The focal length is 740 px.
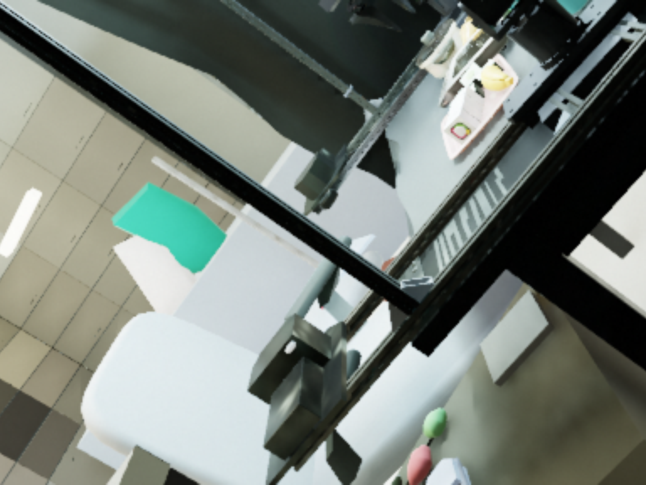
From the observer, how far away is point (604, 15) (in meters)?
0.788

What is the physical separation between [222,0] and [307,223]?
48.42 inches

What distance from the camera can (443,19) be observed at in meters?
1.740

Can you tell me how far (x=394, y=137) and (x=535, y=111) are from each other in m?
0.756

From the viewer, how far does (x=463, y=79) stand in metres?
1.213

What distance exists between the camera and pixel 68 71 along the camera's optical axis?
2.410 feet

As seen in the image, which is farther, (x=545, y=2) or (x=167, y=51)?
(x=167, y=51)

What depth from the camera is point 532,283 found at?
32.18 inches

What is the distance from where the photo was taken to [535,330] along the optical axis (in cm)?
97.3

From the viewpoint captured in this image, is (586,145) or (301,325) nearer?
(586,145)

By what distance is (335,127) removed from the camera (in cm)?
200.8

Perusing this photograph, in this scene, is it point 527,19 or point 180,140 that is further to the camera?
point 527,19

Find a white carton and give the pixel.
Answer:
[534, 325]

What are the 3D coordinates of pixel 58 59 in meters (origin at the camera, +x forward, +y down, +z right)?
(0.737, -0.178, -0.258)

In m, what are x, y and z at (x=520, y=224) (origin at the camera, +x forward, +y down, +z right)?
(0.768, -0.018, 0.206)

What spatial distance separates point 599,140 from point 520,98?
0.150 m

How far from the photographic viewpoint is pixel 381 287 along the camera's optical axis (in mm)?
809

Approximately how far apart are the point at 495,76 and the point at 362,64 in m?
0.889
